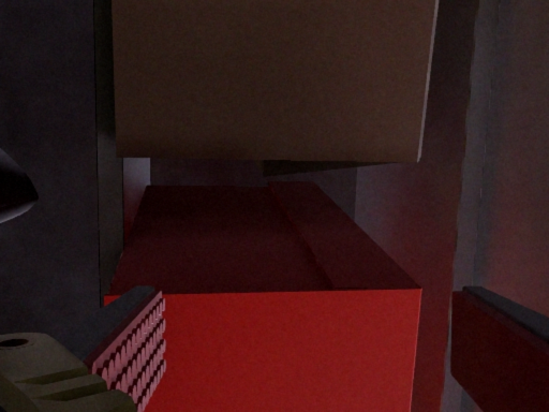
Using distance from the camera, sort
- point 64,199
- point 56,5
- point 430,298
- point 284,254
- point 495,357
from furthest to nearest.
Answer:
point 64,199, point 56,5, point 430,298, point 284,254, point 495,357

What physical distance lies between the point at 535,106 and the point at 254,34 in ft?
0.415

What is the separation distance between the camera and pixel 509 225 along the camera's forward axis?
27.1cm

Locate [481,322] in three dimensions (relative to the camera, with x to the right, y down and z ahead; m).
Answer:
(0.044, 0.025, 0.125)

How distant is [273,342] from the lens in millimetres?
210

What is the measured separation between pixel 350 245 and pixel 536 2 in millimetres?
130

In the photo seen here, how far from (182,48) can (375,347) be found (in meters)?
0.132

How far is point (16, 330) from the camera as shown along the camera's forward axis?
509mm

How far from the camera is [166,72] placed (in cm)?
21.9

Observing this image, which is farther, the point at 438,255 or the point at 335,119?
the point at 438,255

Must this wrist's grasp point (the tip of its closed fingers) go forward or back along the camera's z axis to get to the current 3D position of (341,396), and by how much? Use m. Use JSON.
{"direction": "forward", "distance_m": 0.066}

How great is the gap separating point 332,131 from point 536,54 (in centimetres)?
9.6

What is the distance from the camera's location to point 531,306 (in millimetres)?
267

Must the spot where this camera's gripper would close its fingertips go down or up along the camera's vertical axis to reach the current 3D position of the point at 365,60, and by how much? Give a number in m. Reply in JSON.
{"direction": "up", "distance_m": 0.088}

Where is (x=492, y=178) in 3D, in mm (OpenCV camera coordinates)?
(104, -13, 280)

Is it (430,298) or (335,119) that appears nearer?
(335,119)

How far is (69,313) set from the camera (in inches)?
20.16

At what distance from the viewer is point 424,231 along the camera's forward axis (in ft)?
1.047

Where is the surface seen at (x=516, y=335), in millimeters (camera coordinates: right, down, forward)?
(44, 24, 107)

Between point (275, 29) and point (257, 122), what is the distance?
3.6 cm

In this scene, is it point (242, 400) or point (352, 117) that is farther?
point (352, 117)

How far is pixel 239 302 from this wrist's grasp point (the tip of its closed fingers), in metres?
0.054

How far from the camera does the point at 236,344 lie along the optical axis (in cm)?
20.8

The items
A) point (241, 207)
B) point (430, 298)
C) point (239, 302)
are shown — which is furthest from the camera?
point (241, 207)

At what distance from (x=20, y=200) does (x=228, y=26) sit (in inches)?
4.68

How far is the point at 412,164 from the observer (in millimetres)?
337

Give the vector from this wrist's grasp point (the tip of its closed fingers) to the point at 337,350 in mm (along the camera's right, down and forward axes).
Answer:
(14, 22, 61)
